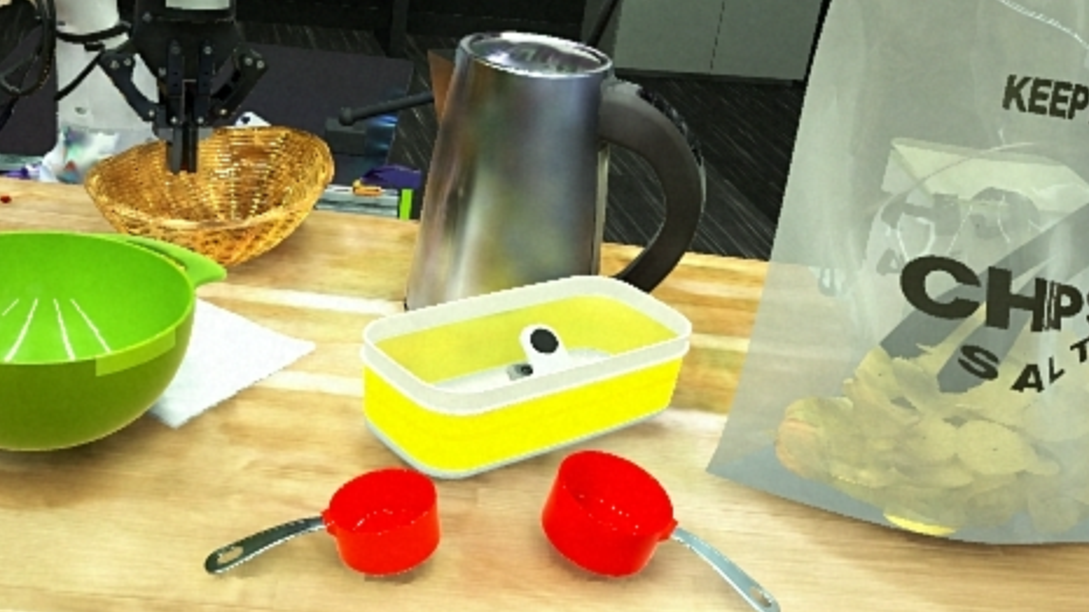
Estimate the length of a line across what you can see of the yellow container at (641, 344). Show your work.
Real size ~ 23.1 cm
Opposite edges: (365, 411), (689, 336)
Apparent size = sqrt((689 - 365)**2 + (411 - 336)**2) = 333 px
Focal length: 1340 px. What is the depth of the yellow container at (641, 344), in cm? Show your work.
Depth = focal length * real size / apparent size = 1340 * 23.1 / 333 = 93.0 cm
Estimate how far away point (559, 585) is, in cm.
77.3
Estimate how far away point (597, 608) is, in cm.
75.8
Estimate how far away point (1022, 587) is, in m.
0.836
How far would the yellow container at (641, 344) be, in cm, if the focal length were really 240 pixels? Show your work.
Depth = focal length * real size / apparent size = 240 * 23.1 / 333 = 16.6 cm
